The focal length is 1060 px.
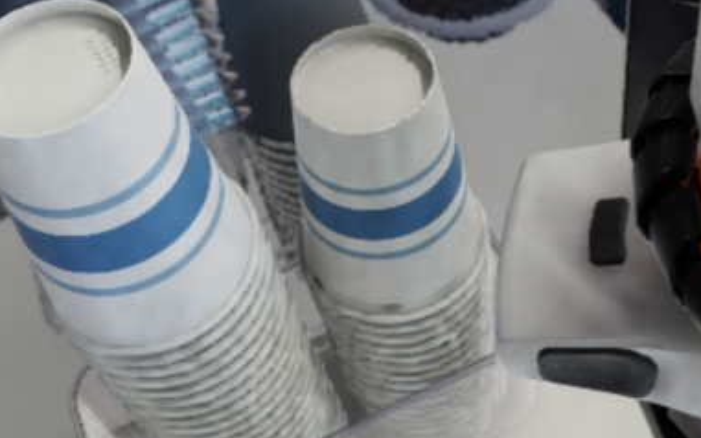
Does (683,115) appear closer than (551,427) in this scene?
Yes

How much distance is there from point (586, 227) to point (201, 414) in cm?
23.3

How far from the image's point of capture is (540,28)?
51.6 cm

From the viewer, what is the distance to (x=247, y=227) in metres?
0.420

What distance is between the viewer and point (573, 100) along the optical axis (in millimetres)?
570

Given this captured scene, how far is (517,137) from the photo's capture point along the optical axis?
0.575 m

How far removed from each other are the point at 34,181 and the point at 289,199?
0.709 ft

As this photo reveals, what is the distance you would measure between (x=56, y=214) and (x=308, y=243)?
0.501 ft

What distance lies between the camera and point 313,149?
16.17 inches

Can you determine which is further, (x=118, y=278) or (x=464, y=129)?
(x=464, y=129)

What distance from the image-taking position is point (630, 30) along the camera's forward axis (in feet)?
1.783

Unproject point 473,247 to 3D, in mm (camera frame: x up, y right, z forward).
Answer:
(-13, 56, 478)

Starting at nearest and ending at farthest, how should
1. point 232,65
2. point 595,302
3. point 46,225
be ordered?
point 595,302, point 46,225, point 232,65

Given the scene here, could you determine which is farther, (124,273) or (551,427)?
(551,427)

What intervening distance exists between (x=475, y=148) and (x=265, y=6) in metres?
0.172

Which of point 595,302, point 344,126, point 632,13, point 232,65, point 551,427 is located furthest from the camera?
point 551,427

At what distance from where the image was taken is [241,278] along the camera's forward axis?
41.2cm

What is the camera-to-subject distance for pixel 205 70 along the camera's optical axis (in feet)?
1.490

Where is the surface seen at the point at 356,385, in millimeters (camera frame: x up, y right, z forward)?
(-87, 3, 553)

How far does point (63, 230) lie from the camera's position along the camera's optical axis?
35.2 cm

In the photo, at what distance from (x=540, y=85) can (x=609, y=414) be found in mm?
191

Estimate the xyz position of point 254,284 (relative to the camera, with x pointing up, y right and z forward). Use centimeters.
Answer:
(-2.6, -3.8, 42.1)

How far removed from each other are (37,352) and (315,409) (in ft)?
0.488
